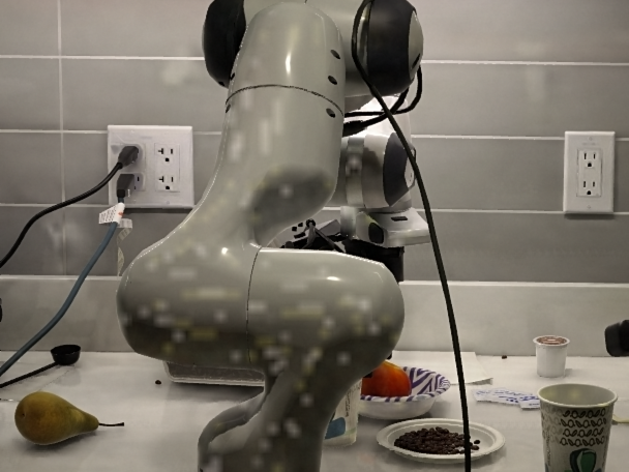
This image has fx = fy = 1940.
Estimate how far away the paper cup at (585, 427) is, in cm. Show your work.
Actual size ~ 7.5 cm
Endpoints: (542, 427), (611, 427)
Apparent size = 611 - 542 = 69 px
Depth = focal length * actual size / apparent size = 1940 * 7.5 / 69 = 210.9 cm
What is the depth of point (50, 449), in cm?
228.0
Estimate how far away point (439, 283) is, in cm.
268.6
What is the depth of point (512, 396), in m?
2.500
